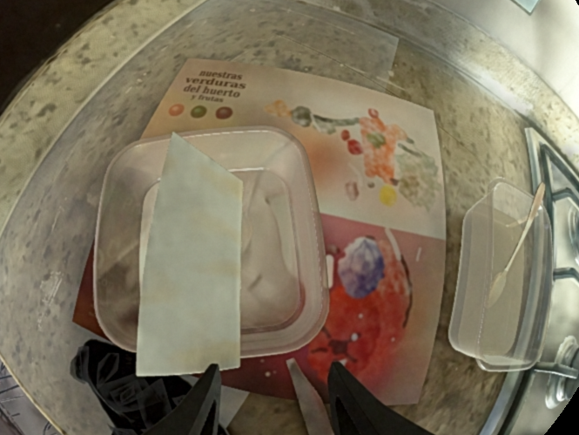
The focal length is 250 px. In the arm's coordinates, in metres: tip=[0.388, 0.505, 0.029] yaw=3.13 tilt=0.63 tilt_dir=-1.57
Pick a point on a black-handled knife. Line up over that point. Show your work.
Black-handled knife: at (322, 429)
Spot straight below the gripper: (270, 342)
Offset right in the image ≈ 0.037 m
Offset up in the image ≈ -0.073 m
Image right, in the arm's axes = (cos(yaw), sin(yaw)) = (cos(3.13), sin(3.13)) = (-1.000, 0.012)
Image up, in the arm's axes = (-sin(yaw), cos(yaw)) = (-0.012, -1.000)
Move = offset right × image right + offset up × image up = 0.037 × (-1.000, 0.012) + (-0.073) × (-0.012, -1.000) = (-0.036, 0.073) m
Target = tip + move = (0.388, 0.505) + (-0.036, 0.073) = (0.352, 0.578) m
Length of the move = √((-0.036)² + 0.073²) = 0.081 m
Lined up before the move (within 0.02 m)? 0.081 ≥ 0.02, so no
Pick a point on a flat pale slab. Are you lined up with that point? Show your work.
Flat pale slab: at (184, 270)
Spot straight below the gripper: (270, 342)
Offset right in the image ≈ -0.047 m
Offset up in the image ≈ 0.045 m
Image right, in the arm's axes = (cos(yaw), sin(yaw)) = (cos(3.13), sin(3.13)) = (-1.000, 0.012)
Image up, in the arm's axes = (-sin(yaw), cos(yaw)) = (-0.012, -1.000)
Move = offset right × image right + offset up × image up = -0.047 × (-1.000, 0.012) + 0.045 × (-0.012, -1.000) = (0.046, -0.046) m
Target = tip + move = (0.388, 0.505) + (0.046, -0.046) = (0.434, 0.459) m
Length of the move = √(0.046² + (-0.046)²) = 0.065 m
Lined up (within 0.02 m)? 0.065 ≥ 0.02, so no
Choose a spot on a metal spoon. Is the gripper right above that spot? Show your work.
Metal spoon: at (537, 200)
Spot straight below the gripper: (270, 342)
Offset right in the image ≈ 0.246 m
Offset up in the image ≈ 0.083 m
Image right, in the arm's axes = (cos(yaw), sin(yaw)) = (cos(3.13), sin(3.13)) = (-1.000, 0.012)
Image up, in the arm's axes = (-sin(yaw), cos(yaw)) = (-0.012, -1.000)
Move = offset right × image right + offset up × image up = 0.246 × (-1.000, 0.012) + 0.083 × (-0.012, -1.000) = (-0.247, -0.080) m
Target = tip + move = (0.388, 0.505) + (-0.247, -0.080) = (0.141, 0.425) m
Length of the move = √((-0.247)² + (-0.080)²) = 0.260 m
Lined up (within 0.02 m)? 0.260 ≥ 0.02, so no
